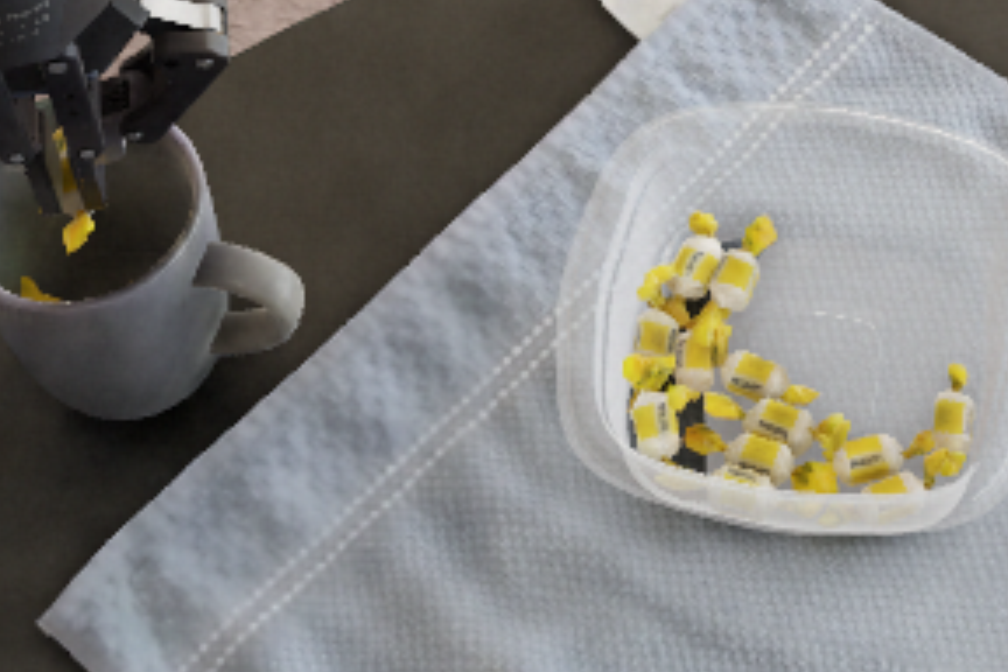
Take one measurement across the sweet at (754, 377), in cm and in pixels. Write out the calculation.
Real size: about 3.9 cm
Endpoints: (710, 344), (791, 405)
Apparent size = sqrt((791 - 710)^2 + (405 - 344)^2) = 101 px
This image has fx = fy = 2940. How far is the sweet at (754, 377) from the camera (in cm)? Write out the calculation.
Distance = focal length * real size / apparent size = 2940 * 3.9 / 101 = 113.5 cm
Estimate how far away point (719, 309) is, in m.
1.103
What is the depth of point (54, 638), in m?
1.047
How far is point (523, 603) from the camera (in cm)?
105.4
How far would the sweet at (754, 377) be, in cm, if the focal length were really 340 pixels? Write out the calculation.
Distance = focal length * real size / apparent size = 340 * 3.9 / 101 = 13.1 cm
